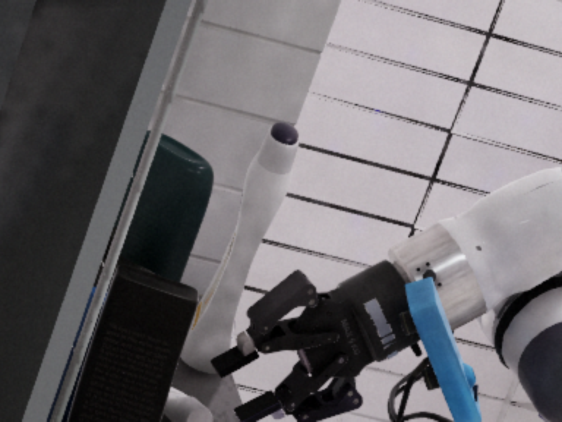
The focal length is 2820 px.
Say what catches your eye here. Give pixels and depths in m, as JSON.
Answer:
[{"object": "black bottle", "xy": [135, 336], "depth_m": 2.181}, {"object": "large white bottle", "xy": [207, 331], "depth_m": 2.462}]

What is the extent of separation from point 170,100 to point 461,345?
1957mm

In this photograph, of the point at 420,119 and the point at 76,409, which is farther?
the point at 420,119

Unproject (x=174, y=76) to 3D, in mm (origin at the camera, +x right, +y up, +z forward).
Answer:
(-78, 99, 2083)

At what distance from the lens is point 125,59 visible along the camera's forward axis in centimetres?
211.4

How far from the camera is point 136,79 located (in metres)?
2.058

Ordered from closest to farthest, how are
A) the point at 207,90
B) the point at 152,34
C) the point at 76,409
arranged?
the point at 152,34
the point at 76,409
the point at 207,90

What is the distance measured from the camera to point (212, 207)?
262.9 cm

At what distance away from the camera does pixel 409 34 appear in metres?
3.792

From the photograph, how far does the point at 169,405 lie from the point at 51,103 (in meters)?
0.270

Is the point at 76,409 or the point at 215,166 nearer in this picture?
the point at 76,409

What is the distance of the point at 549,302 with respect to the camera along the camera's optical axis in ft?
7.862

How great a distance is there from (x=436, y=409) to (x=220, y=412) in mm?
1636

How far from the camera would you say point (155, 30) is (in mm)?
2039

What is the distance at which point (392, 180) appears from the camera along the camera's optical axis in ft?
12.710

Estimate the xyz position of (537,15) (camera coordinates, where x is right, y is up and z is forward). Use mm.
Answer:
(348, 265, 3815)

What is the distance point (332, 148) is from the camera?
3.839m

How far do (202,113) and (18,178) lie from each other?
249 millimetres
